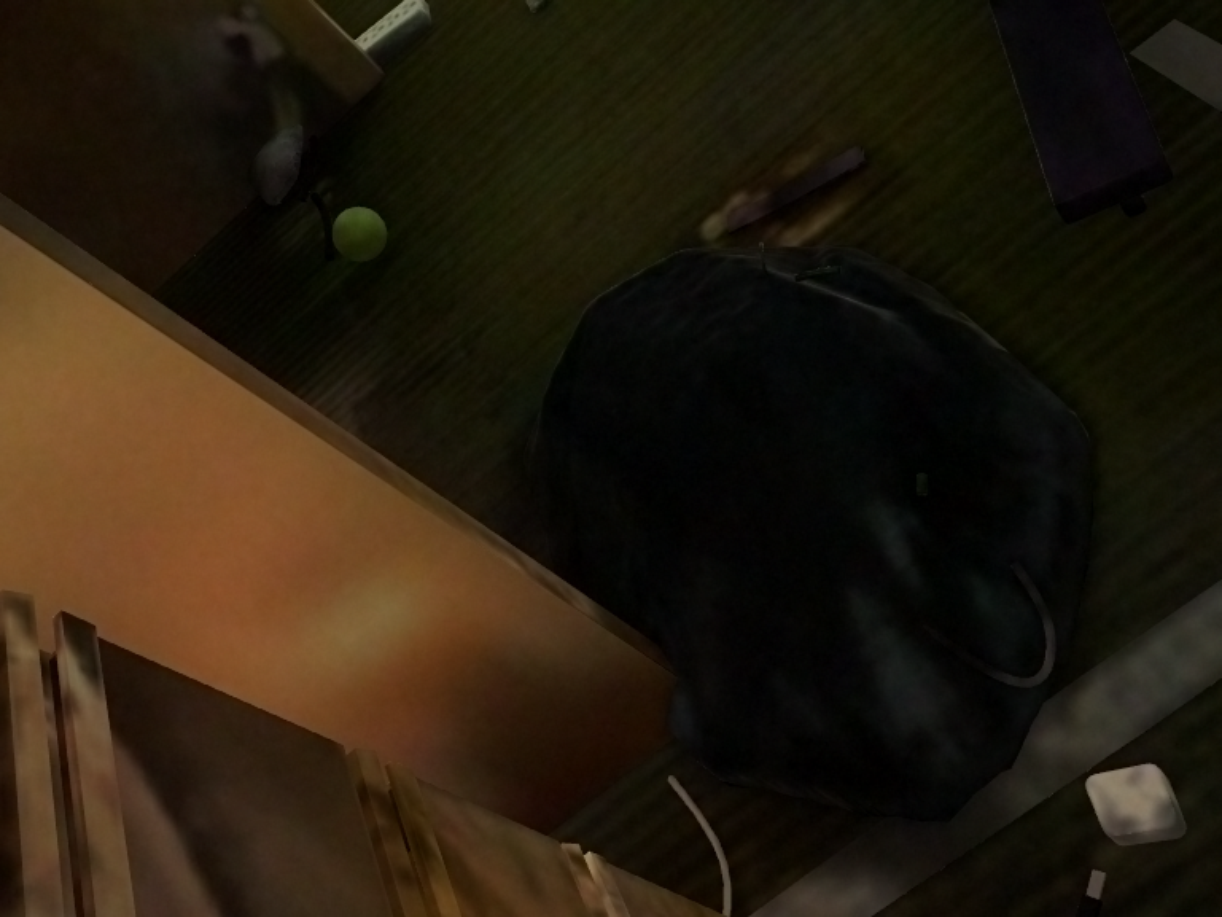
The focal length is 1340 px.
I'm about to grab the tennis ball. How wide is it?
0.06m

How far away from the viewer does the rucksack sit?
0.89m

